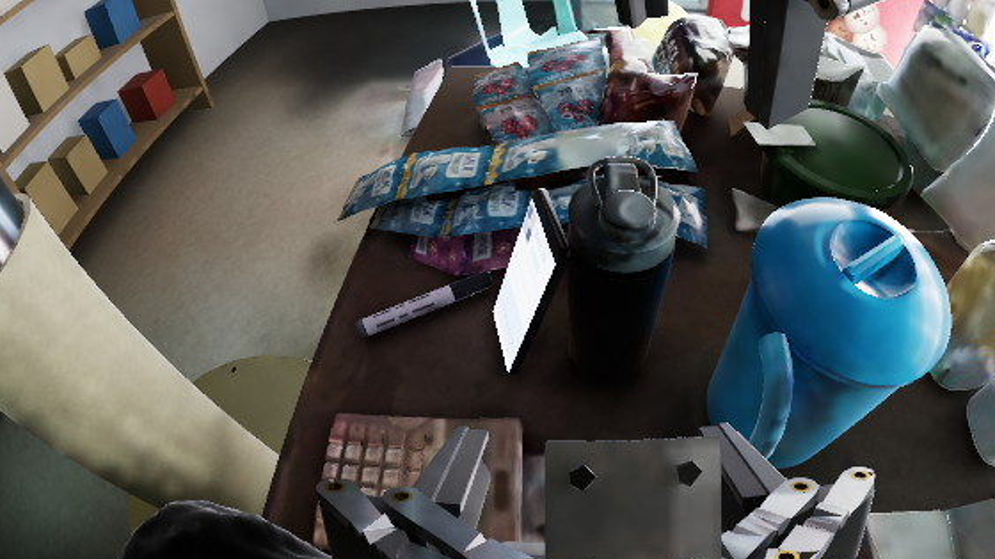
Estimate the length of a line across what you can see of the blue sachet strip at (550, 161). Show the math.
Physical span ≈ 38.0 cm
Edge pixels: (352, 189), (683, 143)
Span in pixels = √((683 - 352)² + (189 - 143)²) = 334 px
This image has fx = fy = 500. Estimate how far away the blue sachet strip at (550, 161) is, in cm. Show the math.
Distance from the camera = focal length × physical span / span in pixels = 500 × 38.0 / 334 = 56.9 cm
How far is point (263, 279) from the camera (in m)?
1.393
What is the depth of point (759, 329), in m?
0.274
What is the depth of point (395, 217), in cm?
51.7
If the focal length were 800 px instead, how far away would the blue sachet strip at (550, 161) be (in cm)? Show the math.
Distance from the camera = focal length × physical span / span in pixels = 800 × 38.0 / 334 = 91.0 cm
